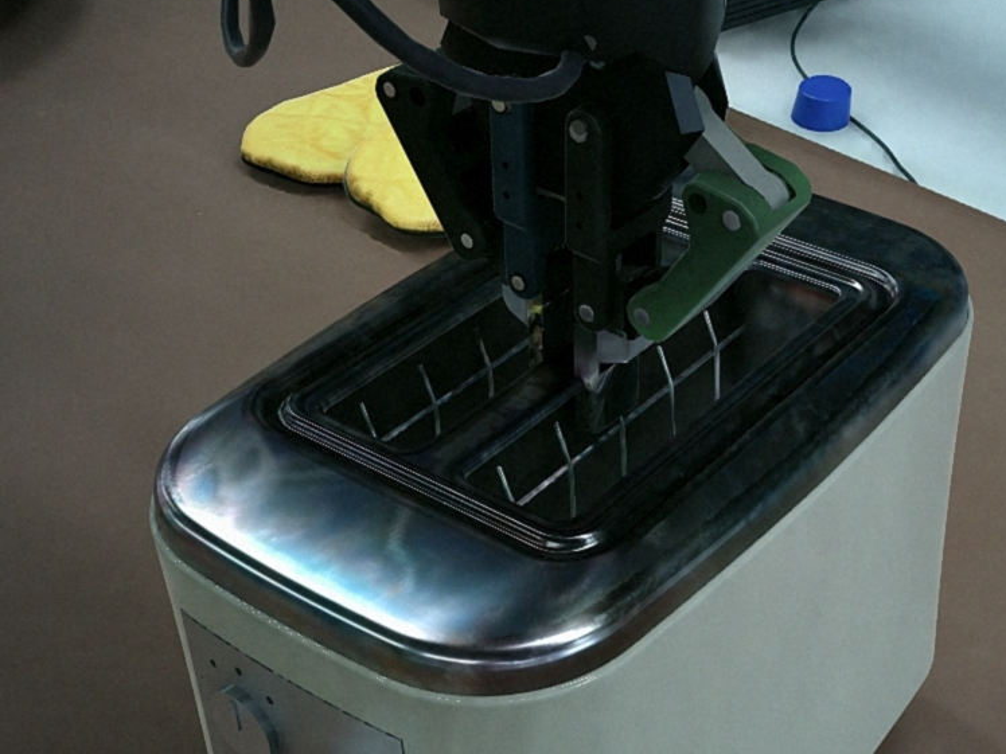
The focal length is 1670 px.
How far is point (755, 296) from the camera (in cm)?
53.9
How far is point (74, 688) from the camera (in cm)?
64.3
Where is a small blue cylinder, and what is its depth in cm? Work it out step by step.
Location: (821, 96)
Opposite edges: (793, 103), (851, 103)
Span in pixels = 851 - 793 = 58 px
Real span: about 3.7 cm
Depth = focal length * real span / span in pixels = 1670 * 3.7 / 58 = 106.5 cm
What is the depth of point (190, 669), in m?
0.463
